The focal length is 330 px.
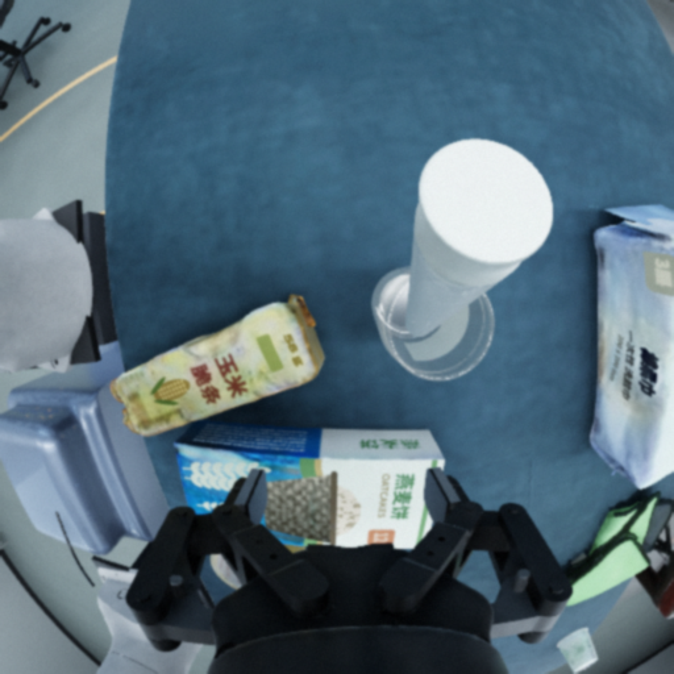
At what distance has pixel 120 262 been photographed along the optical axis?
0.26m

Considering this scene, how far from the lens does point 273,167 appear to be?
0.784 feet

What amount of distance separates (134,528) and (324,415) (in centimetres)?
39.7

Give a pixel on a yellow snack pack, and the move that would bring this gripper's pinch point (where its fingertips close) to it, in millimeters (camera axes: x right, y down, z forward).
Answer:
(200, 363), offset (-101, -59, 52)

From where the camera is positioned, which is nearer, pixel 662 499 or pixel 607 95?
pixel 607 95

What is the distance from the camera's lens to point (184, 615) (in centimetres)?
6.8

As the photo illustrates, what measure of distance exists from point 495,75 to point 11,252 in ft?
1.48

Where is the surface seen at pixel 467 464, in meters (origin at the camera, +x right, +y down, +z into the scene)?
(0.122, 0.118, 0.278)

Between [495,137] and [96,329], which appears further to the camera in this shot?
[96,329]

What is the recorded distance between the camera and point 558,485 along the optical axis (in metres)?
0.28

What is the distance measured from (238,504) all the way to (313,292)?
0.559 ft

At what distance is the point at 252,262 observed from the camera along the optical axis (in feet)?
0.84

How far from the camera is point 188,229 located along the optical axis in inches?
9.95

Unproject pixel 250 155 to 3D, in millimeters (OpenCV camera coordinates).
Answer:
(-71, -148, 238)

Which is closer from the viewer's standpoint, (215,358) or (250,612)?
(250,612)

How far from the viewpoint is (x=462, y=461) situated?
277mm

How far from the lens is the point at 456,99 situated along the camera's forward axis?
21.6 cm

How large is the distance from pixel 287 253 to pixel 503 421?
0.24 meters
